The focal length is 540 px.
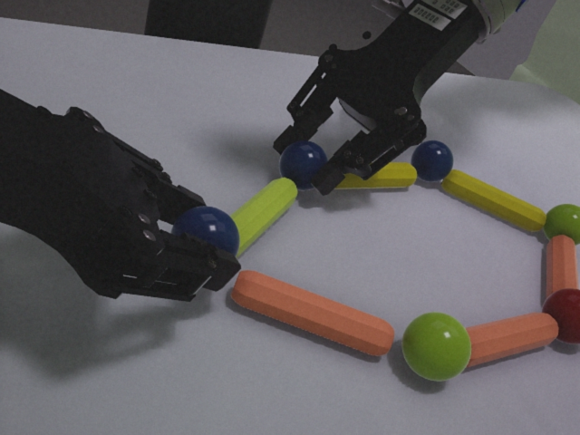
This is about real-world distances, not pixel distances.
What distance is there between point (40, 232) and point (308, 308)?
5.17 inches

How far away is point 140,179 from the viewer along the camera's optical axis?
0.22 metres

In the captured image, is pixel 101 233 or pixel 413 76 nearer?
pixel 101 233

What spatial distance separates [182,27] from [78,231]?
1.370 ft

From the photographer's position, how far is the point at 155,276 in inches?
7.80

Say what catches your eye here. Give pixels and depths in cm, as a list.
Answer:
- green ball [429, 340]: 25.8 cm
- lime green stick [262, 210]: 31.2 cm
- yellow stick [485, 196]: 42.5 cm
- orange stick [361, 325]: 26.6 cm
- blue ball [439, 162]: 42.0 cm

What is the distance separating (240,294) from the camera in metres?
0.27

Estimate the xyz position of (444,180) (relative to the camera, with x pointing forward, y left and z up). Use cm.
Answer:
(43.3, -12.4, 3.0)

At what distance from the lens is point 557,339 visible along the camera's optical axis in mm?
329

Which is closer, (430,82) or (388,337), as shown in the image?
(388,337)

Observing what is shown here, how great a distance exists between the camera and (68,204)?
0.592ft

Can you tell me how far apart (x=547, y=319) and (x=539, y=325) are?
0.01m

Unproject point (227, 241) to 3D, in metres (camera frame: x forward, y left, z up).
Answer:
(0.250, 0.029, -0.011)

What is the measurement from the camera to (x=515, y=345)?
29.7 centimetres

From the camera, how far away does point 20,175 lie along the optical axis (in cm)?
16.7

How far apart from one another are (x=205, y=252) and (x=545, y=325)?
8.19 inches

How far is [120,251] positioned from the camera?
0.683 ft

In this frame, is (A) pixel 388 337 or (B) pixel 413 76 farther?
(B) pixel 413 76
